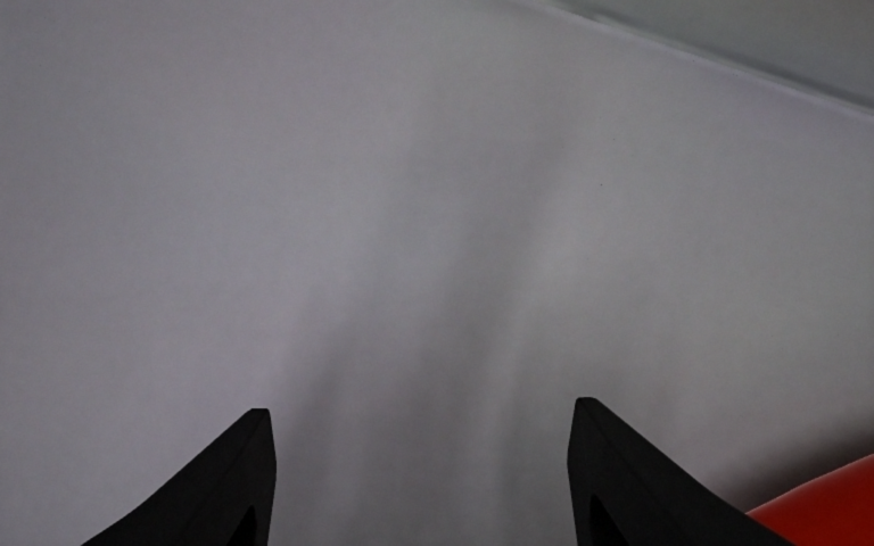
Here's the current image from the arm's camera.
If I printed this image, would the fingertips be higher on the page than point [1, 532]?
Yes.
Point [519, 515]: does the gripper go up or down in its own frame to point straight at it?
You'd move down.
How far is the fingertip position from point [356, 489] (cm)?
My estimate: 8.7 centimeters.
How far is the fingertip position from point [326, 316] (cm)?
My estimate: 9.5 centimeters.
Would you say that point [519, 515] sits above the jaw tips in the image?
No.
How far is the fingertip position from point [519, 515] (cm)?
My estimate: 9.2 centimeters.
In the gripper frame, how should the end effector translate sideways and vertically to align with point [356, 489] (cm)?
The gripper should go 1.8 centimeters left and 6.8 centimeters down.
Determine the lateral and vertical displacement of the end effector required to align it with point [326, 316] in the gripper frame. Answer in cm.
To line the gripper up with point [326, 316] in its own frame, it should move 2.8 centimeters left and 3.4 centimeters down.
